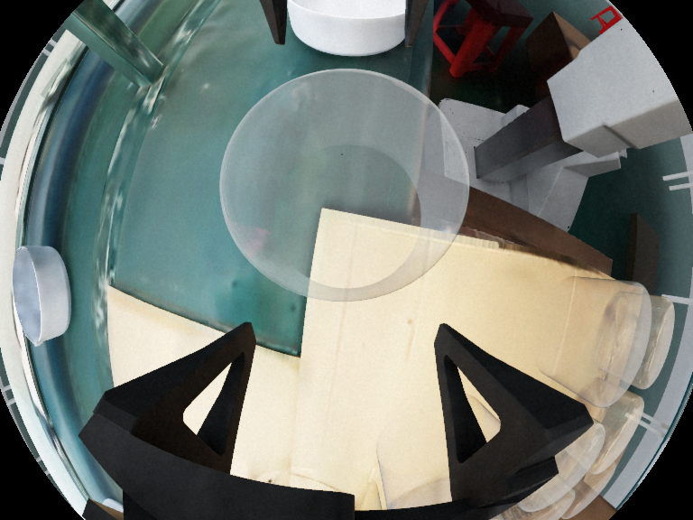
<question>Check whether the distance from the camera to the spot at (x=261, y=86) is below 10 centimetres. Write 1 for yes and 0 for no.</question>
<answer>0</answer>
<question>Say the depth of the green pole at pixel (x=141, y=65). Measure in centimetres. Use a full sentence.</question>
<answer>Looking through the camera, the green pole at pixel (x=141, y=65) is about 20.3 centimetres away.</answer>
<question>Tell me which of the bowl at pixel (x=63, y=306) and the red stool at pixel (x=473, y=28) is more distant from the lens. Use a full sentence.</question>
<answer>For the bowl at pixel (x=63, y=306) versus the red stool at pixel (x=473, y=28), the deeper object is the red stool.</answer>
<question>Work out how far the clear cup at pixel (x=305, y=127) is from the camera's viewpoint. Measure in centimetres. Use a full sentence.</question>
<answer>The estimated depth of the clear cup at pixel (x=305, y=127) from the camera is 13.3 centimetres.</answer>
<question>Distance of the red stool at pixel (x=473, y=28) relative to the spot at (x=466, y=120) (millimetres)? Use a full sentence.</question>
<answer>Going straight from the spot at (x=466, y=120) to the red stool at pixel (x=473, y=28) covers 525 millimetres.</answer>
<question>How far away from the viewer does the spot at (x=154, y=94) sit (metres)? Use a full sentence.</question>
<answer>The estimated depth of the spot at (x=154, y=94) from the camera is 0.248 metres.</answer>
